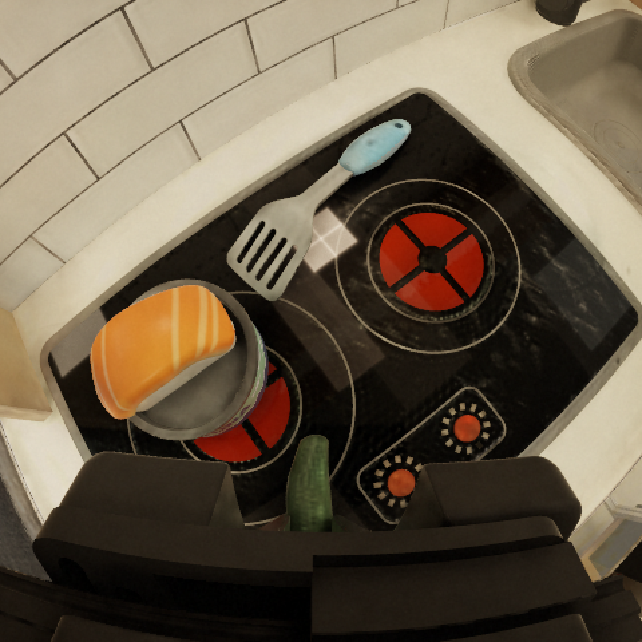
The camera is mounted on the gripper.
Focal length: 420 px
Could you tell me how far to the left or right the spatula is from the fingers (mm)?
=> 5 mm to the left
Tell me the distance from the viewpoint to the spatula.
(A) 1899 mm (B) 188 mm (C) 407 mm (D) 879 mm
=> B
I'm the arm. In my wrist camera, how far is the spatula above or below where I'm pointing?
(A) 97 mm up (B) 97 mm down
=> A
